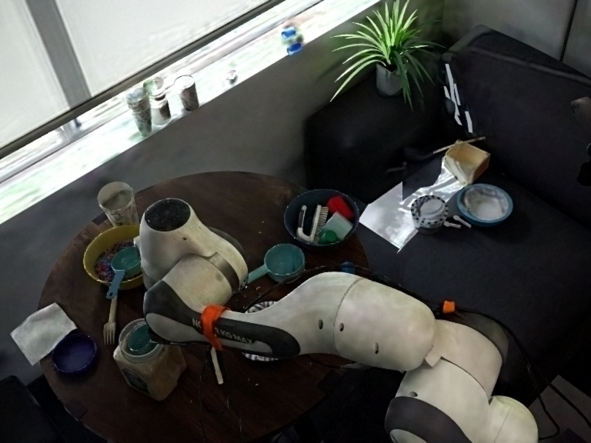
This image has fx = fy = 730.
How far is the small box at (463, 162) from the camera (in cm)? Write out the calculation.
Real size ~ 14.0 cm
Opposite edges: (452, 174), (478, 148)
Apparent size = sqrt((478 - 452)**2 + (174 - 148)**2) = 37 px
Distance from the camera = focal length * real size / apparent size = 730 * 14.0 / 37 = 276.2 cm
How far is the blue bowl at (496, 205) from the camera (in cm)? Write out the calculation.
Real size ~ 19.4 cm
Opposite edges: (458, 205), (513, 205)
Apparent size = 513 - 458 = 55 px
Distance from the camera = focal length * real size / apparent size = 730 * 19.4 / 55 = 257.5 cm
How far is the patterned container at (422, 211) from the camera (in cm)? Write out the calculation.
Real size ~ 12.5 cm
Opposite edges: (411, 214), (447, 214)
Apparent size = 447 - 411 = 36 px
Distance from the camera = focal length * real size / apparent size = 730 * 12.5 / 36 = 253.5 cm
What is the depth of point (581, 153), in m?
2.402
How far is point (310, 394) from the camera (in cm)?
147.2
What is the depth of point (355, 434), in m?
2.537
